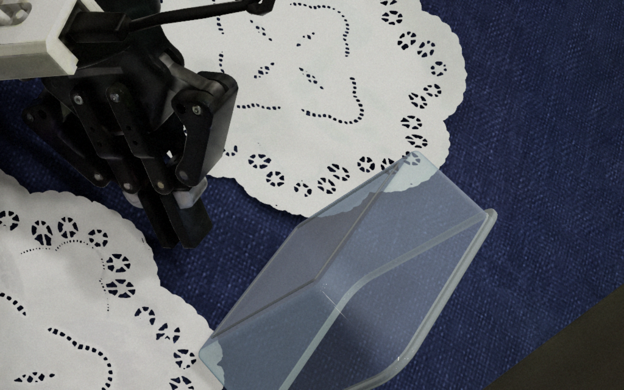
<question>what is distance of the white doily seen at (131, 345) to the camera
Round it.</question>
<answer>Roughly 0.71 metres</answer>
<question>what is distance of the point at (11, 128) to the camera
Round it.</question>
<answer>Roughly 0.75 metres</answer>
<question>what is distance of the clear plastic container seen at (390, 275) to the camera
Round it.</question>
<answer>Roughly 0.64 metres</answer>
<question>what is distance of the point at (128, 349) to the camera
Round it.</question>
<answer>Roughly 0.71 metres</answer>
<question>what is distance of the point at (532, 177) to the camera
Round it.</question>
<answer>Roughly 0.92 metres</answer>
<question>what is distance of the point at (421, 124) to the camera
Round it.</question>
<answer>Roughly 0.90 metres</answer>
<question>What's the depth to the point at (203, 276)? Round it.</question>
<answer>Roughly 0.76 metres</answer>
